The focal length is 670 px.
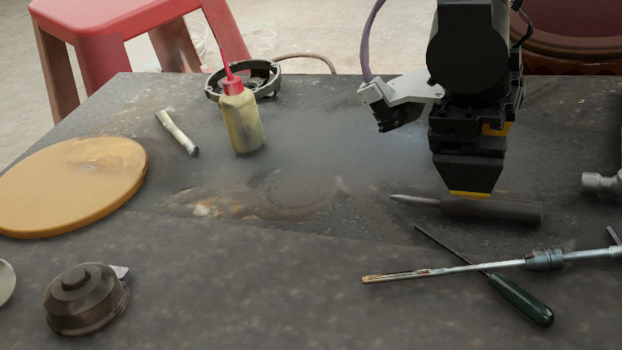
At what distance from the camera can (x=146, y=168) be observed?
82.6 centimetres

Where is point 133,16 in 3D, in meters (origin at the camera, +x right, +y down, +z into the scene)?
(-0.334, -0.298, 1.264)

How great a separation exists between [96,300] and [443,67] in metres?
0.374

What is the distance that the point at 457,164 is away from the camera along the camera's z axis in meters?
0.572

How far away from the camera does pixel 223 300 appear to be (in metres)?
0.628

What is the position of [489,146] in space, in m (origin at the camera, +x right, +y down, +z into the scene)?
(0.149, -0.024, 0.560)

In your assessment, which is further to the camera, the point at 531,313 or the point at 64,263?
the point at 64,263

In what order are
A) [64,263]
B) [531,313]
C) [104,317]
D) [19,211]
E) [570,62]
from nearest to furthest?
[531,313] → [104,317] → [64,263] → [19,211] → [570,62]

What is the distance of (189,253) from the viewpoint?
2.267ft

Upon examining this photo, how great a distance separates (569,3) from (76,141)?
0.869 meters

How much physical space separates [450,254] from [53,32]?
1.033 m

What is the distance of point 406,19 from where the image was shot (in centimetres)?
220.5

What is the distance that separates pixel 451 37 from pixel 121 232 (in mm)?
444

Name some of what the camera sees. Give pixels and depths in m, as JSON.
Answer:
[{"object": "green handled screwdriver", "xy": [543, 320], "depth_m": 0.527}, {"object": "grey round metal motor housing", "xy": [262, 68], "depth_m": 0.970}, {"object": "beige squeeze bottle", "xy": [249, 134], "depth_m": 0.807}, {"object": "round orange board", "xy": [64, 194], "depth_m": 0.798}, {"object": "wooden handled hammer", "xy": [589, 181], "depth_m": 0.638}, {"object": "dark brown motor cover", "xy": [98, 290], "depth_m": 0.621}]

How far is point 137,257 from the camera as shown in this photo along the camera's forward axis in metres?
0.701

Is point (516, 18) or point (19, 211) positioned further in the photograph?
point (516, 18)

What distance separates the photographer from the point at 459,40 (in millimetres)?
461

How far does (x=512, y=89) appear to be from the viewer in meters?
0.589
